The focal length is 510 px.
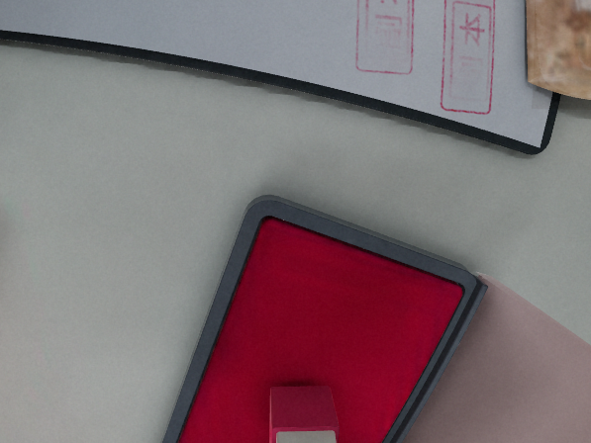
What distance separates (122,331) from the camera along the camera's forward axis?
0.167m

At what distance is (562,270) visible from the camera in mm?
174

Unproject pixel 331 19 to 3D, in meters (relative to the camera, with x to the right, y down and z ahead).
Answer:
(0.011, -0.059, 0.141)

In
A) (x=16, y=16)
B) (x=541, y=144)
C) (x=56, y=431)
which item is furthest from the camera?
(x=56, y=431)

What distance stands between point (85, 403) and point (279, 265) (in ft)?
0.313

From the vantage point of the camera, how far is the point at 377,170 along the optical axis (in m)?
0.159

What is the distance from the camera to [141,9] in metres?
0.135

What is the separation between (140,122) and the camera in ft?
0.492

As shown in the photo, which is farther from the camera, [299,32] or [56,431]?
[56,431]

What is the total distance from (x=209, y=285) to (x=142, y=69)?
7.3 centimetres

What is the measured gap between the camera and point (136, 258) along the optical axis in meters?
0.161

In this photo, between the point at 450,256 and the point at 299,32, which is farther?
the point at 450,256

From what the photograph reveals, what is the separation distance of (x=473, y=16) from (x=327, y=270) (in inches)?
3.63

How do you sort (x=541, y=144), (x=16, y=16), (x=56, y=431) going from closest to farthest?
(x=16, y=16) → (x=541, y=144) → (x=56, y=431)

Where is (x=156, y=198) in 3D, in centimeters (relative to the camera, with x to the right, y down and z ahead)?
(-4.4, -0.7, 15.6)

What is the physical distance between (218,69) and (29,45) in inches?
2.50

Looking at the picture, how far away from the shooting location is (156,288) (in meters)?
0.164

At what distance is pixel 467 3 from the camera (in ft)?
0.467

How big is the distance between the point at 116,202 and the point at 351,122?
0.079 metres

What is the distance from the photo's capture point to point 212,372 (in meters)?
0.163

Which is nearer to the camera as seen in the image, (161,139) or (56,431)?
(161,139)

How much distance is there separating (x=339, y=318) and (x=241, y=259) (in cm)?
3.7

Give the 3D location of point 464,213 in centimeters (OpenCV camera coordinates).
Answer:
(5.7, -0.3, 16.5)
